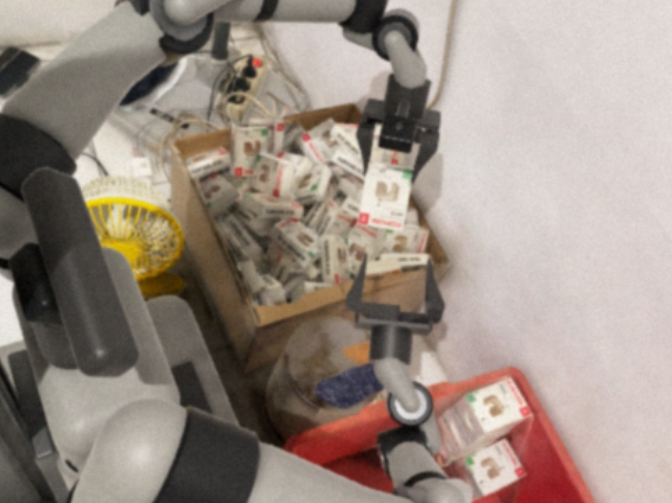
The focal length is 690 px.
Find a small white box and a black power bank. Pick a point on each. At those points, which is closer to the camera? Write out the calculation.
Small white box: at (377, 212), depth ≈ 98.6 cm
Black power bank: at (9, 75), depth ≈ 155.0 cm
Depths: 98.6 < 155.0
Closer: small white box
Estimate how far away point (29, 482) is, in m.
0.78
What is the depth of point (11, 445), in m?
0.67
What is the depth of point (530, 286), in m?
1.06
